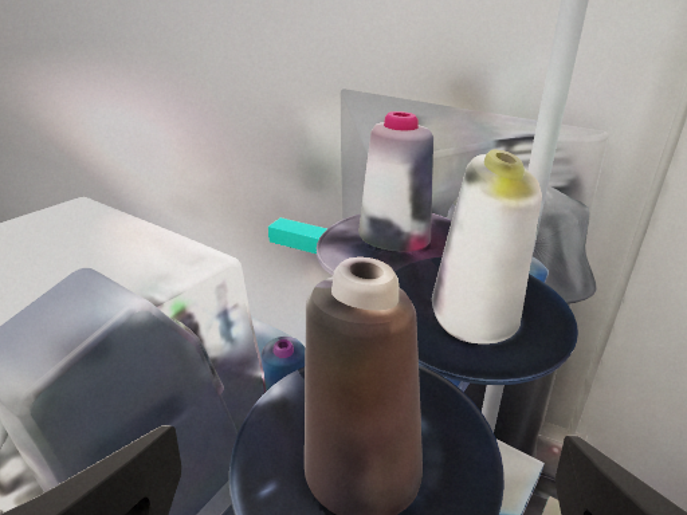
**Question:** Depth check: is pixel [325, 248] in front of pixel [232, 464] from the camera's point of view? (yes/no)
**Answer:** No

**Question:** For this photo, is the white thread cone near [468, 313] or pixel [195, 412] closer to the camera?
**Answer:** white thread cone near [468, 313]

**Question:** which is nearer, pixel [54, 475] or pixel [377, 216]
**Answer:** pixel [54, 475]

